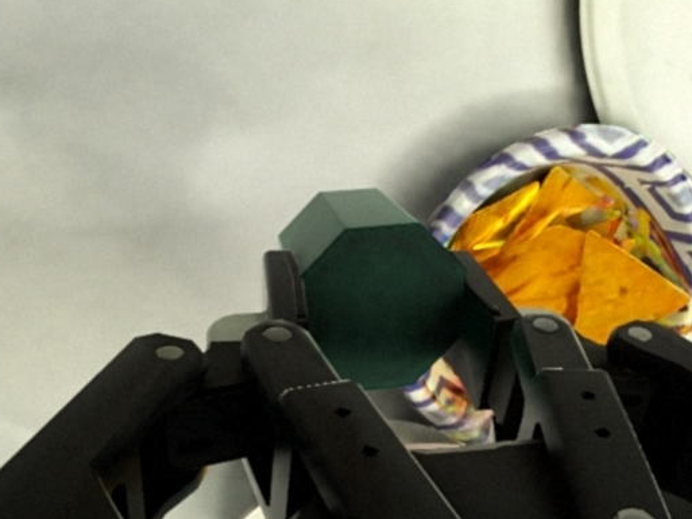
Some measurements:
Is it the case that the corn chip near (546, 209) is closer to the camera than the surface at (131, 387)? Nope.
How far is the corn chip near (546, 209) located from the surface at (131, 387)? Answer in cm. 22.6 centimetres.
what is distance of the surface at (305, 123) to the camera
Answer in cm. 27.8 centimetres.
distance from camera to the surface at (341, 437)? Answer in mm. 90 millimetres.
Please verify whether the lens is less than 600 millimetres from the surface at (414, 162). Yep.
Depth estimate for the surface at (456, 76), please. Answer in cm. 28.1 centimetres.
